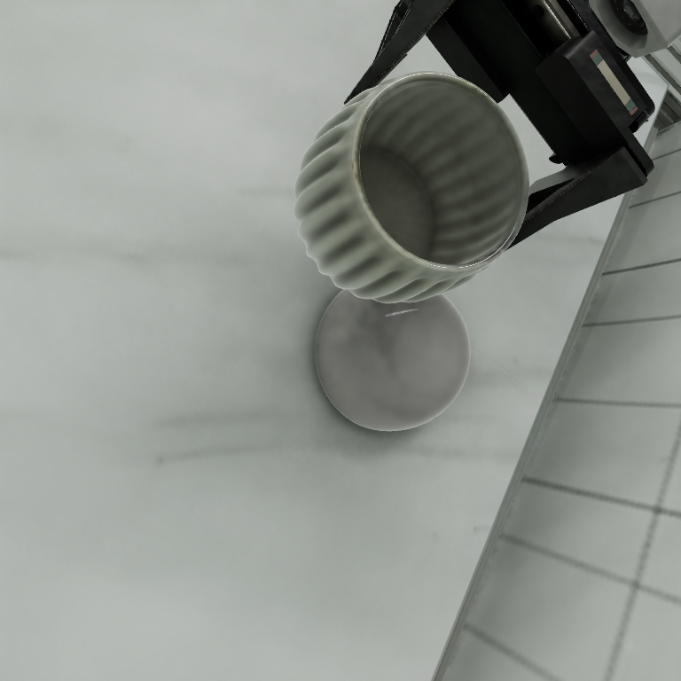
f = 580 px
| the pale purple bowl at (x=416, y=363) depth (cm) | 38 |
| d(the small ribbed round pot at (x=437, y=151), the point at (x=35, y=355)) (cm) | 25 |
| proximity winner the point at (x=168, y=39) vs the small ribbed round pot at (x=437, y=151) | small ribbed round pot at (x=437, y=151) |
| range the pale purple bowl at (x=416, y=363) to the point at (x=28, y=319) (cm) | 24 |
| farther one between the point at (x=285, y=489) and the point at (x=35, y=355) | point at (x=285, y=489) |
| less depth (the point at (x=41, y=480) vs the point at (x=607, y=488)) | point at (x=41, y=480) |
| the point at (x=9, y=595)–the point at (x=41, y=480) distance (cm) | 6 |
| lens-to-point at (x=9, y=595) distance (cm) | 33 |
